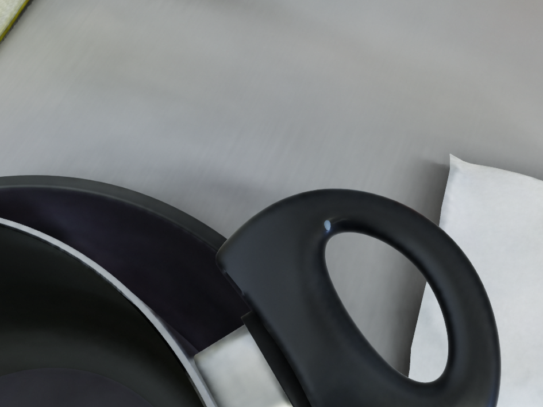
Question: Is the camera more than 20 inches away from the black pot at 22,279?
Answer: no

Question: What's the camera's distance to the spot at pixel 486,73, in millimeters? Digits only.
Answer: 290

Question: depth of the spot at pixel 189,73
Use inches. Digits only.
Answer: 12.4

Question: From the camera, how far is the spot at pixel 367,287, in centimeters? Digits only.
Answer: 24.2

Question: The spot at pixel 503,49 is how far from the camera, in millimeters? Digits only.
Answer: 296

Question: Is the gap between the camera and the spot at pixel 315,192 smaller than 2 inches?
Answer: no

